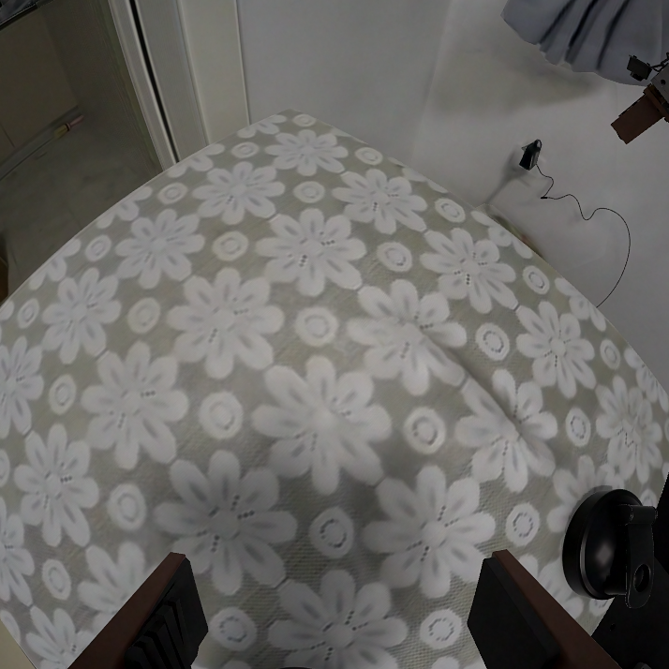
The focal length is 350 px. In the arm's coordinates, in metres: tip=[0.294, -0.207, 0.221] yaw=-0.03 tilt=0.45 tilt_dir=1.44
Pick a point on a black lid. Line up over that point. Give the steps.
Black lid: pixel (606, 567)
Where the gripper would land: (323, 538)
Offset right in the image: about 0.201 m
Offset up in the image: about -0.048 m
Image right, in the arm's axes = (cos(yaw), sin(yaw)) = (cos(-0.03), sin(-0.03)) = (1.000, -0.030)
Image up, in the arm's axes = (-sin(yaw), cos(yaw)) = (0.030, 1.000)
Move = offset right * image right + offset up * image up = 0.201 * (1.000, -0.030) + (-0.048) * (0.030, 1.000) = (0.200, -0.054) m
New position = tip + move = (0.294, -0.207) + (0.200, -0.054) = (0.494, -0.261) m
Length of the move = sqrt(0.200^2 + (-0.054)^2) = 0.207 m
Lined up before moving (within 0.02 m)? 0.207 >= 0.02, so no
